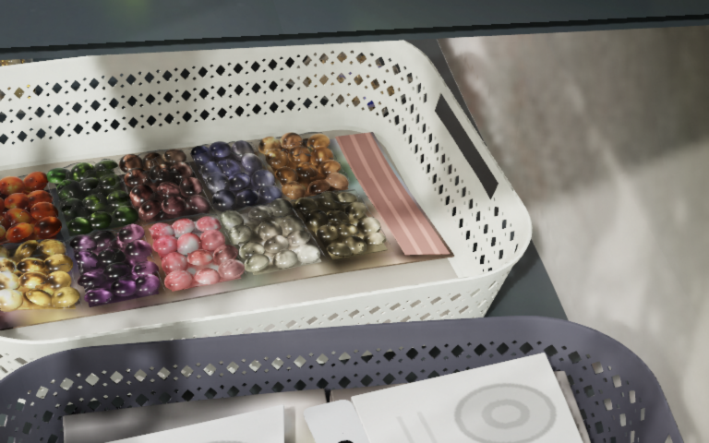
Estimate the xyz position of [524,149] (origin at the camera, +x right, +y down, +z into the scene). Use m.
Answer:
(0.112, -0.048, 1.037)

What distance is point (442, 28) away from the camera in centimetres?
47.3

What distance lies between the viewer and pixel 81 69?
1.01m

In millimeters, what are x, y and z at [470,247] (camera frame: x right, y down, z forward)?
(71, 16, 964)

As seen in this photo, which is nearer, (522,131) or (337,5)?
(337,5)

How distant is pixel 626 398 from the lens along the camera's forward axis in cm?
82.6

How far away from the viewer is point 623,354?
0.82 meters

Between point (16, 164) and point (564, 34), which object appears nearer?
point (564, 34)

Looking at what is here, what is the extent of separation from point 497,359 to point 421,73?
262mm

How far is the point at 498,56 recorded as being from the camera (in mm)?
1082

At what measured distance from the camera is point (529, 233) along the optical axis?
0.90 meters

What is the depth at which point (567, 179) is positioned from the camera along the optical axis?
37.73 inches

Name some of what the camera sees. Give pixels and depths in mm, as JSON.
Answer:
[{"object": "multicoloured packet", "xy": [282, 193], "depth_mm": 1013}, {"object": "white basket", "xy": [447, 291], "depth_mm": 868}, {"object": "dark grey basket", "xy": [649, 433], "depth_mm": 802}]

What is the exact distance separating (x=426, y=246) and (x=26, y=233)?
246 mm

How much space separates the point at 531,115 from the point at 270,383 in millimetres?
292

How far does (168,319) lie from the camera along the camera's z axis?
3.006ft

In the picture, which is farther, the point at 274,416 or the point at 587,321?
the point at 587,321

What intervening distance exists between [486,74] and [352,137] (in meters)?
0.12
